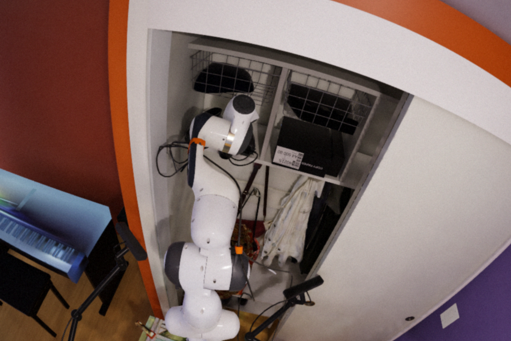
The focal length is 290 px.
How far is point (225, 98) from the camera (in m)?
1.285
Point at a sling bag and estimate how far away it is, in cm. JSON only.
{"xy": [259, 233], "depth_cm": 184.9}
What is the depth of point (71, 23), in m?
1.062
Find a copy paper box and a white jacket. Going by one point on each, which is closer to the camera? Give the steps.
Copy paper box: pixel (298, 154), depth ~ 111.1 cm
White jacket: pixel (280, 241), depth ~ 167.8 cm
Depths: 111.1 < 167.8
Closer: copy paper box
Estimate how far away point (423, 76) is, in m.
0.555
